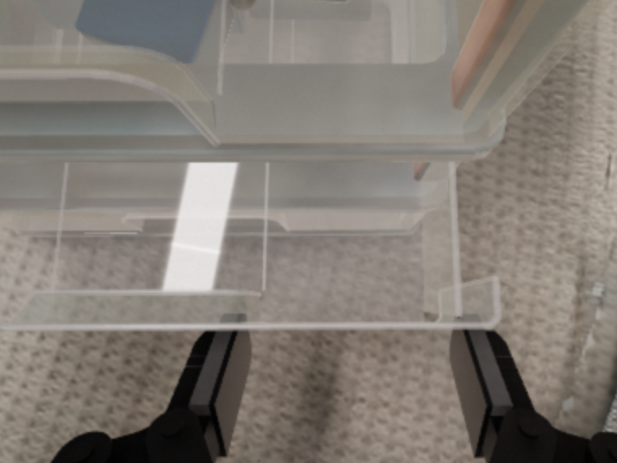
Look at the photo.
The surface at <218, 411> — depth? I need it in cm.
About 11.5 centimetres.
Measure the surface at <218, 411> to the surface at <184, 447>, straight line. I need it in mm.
That's roughly 15 millimetres.
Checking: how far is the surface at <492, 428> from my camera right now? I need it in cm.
I'd say 10.5 centimetres.
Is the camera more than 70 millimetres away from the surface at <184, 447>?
Yes.
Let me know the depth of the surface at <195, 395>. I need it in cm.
Looks like 11.5 centimetres.
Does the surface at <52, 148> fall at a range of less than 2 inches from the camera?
No.
